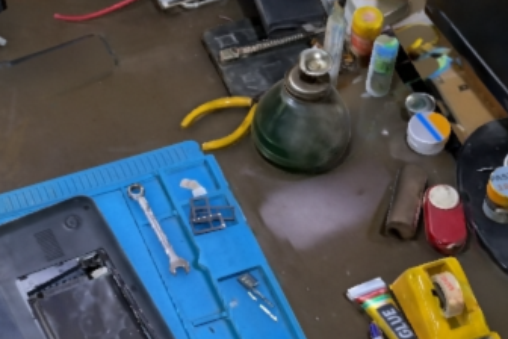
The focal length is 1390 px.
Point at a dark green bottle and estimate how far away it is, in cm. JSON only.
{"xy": [300, 129], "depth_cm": 118.1}
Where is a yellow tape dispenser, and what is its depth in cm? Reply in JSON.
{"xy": [457, 311], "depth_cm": 109.3}
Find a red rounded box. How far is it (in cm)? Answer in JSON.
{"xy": [439, 197], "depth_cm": 118.1}
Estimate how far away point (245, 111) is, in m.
1.260
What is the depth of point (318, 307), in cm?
114.1
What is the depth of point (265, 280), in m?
1.150
